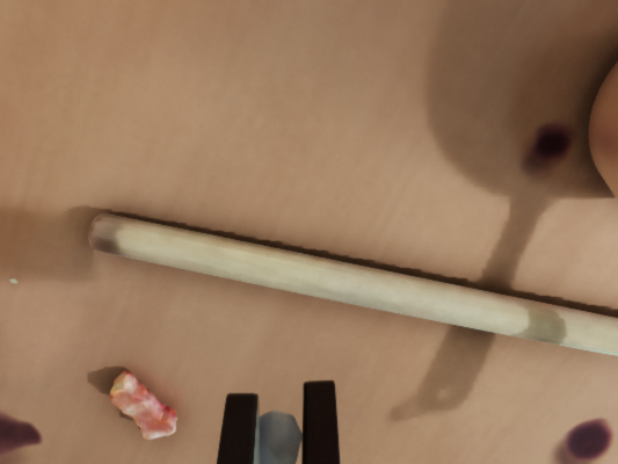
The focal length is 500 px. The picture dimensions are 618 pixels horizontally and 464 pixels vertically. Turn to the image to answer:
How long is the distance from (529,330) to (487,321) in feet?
0.046

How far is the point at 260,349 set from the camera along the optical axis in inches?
6.94

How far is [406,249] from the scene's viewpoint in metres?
0.164

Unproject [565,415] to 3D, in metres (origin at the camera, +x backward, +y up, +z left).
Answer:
(-0.192, -0.069, -0.096)

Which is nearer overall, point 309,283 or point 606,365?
point 309,283

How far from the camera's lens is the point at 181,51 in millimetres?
138

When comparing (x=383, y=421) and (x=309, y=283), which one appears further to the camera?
(x=383, y=421)

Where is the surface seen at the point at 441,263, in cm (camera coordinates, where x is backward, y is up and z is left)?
(-16.6, -1.0, -4.3)

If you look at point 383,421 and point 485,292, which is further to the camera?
point 383,421

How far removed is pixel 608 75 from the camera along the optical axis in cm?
14.3

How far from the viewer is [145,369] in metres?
0.178

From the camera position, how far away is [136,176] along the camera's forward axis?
5.95 inches

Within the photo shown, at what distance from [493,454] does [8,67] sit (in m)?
0.213

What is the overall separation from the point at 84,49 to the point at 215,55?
0.119 ft

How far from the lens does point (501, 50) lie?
0.142 m

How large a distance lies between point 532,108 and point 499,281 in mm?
56

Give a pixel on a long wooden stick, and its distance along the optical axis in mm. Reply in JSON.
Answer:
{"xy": [251, 267], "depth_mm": 152}

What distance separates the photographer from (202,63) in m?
0.140
